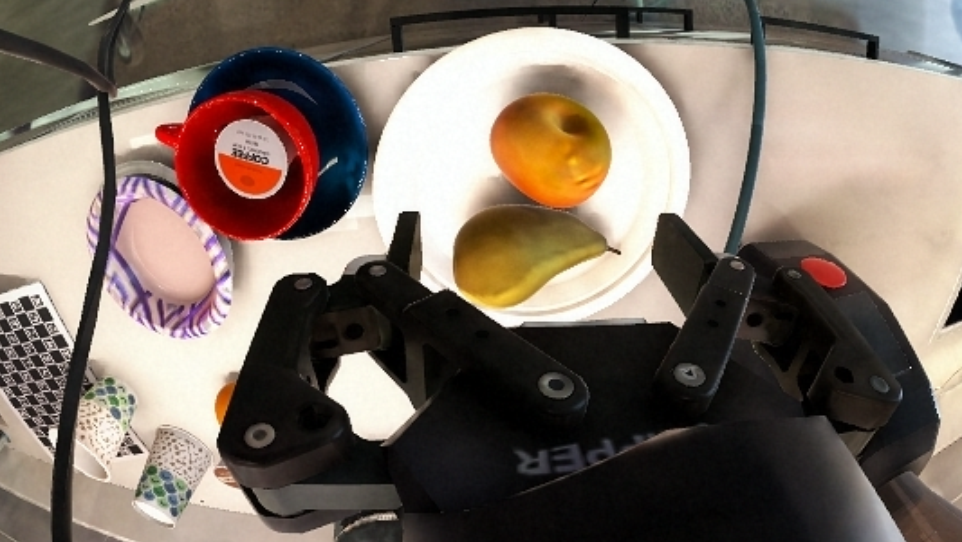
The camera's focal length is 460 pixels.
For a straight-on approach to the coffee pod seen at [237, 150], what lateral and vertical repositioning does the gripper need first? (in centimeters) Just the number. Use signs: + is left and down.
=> [16.2, -0.5]
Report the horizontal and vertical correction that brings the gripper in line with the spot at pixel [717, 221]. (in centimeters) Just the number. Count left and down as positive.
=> [-18.0, 7.0]
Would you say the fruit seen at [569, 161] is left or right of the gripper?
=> right
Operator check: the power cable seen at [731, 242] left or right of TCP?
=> right
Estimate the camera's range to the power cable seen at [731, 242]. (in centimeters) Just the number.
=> 25.5
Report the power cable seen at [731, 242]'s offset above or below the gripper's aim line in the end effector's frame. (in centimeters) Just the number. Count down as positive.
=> 4.8
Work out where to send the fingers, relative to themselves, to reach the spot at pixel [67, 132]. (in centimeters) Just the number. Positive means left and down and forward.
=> [37.6, -2.1, 14.6]
